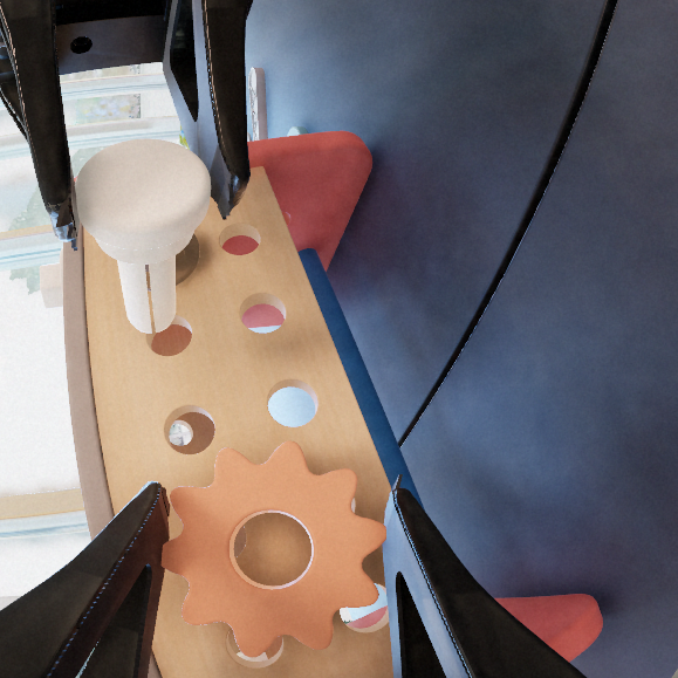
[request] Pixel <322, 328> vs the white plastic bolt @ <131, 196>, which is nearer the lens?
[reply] the white plastic bolt @ <131, 196>
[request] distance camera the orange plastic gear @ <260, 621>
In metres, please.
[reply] 0.085 metres
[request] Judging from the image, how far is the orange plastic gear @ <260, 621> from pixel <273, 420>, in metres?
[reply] 0.065 metres
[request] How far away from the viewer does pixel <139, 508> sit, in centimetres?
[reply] 8.2 centimetres
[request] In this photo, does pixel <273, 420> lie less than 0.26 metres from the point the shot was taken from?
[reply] yes
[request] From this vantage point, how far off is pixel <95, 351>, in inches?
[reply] 5.3 inches
